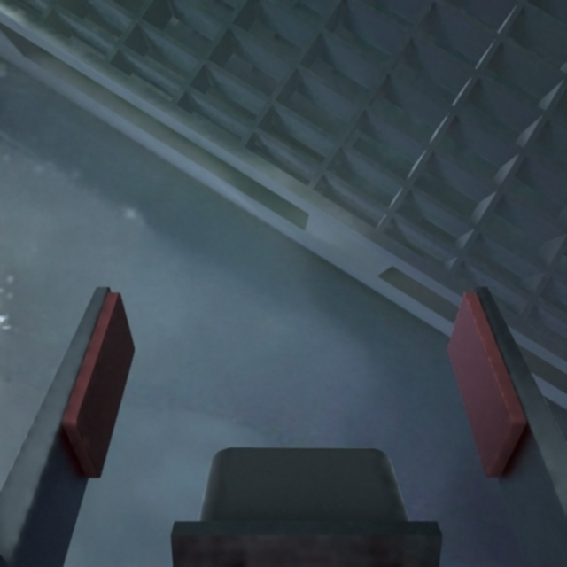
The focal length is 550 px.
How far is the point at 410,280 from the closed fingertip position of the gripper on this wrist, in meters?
0.33

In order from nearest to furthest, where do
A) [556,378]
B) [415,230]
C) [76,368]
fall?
[76,368]
[415,230]
[556,378]

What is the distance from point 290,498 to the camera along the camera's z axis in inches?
2.44

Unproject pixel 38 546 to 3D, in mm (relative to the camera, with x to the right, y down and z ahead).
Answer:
(-47, 50, 104)

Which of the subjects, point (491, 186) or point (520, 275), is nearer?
point (491, 186)

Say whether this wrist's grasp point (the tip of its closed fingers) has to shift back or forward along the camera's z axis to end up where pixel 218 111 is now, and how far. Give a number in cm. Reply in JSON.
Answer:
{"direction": "forward", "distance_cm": 23.0}

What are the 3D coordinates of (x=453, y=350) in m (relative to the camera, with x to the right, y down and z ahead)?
(0.048, 0.019, 0.155)

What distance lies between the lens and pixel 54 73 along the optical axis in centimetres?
48.1

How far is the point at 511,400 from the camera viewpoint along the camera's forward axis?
4.69 inches

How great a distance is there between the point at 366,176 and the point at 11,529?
345mm

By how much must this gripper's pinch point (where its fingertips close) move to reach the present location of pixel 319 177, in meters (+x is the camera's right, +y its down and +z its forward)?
(0.022, -0.083, 0.222)

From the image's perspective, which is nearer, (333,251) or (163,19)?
(163,19)

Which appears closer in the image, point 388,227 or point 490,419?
point 490,419

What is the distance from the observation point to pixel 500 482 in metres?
0.13

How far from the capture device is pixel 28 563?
10.0cm

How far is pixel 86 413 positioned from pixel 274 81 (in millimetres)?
453

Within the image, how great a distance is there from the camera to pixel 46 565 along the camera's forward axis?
0.11 meters

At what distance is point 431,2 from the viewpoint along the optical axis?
391 millimetres

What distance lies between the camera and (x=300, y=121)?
380 millimetres

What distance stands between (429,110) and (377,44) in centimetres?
7.0

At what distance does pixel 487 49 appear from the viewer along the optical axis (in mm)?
405

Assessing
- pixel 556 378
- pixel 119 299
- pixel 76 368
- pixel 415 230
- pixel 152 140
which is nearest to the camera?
pixel 76 368

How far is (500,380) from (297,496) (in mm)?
77

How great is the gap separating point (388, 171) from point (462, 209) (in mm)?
158

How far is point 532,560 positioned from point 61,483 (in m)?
0.10

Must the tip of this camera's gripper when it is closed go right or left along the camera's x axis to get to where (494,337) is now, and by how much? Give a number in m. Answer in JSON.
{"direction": "right", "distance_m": 0.049}

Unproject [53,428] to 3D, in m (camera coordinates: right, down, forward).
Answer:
(-0.047, 0.030, 0.113)
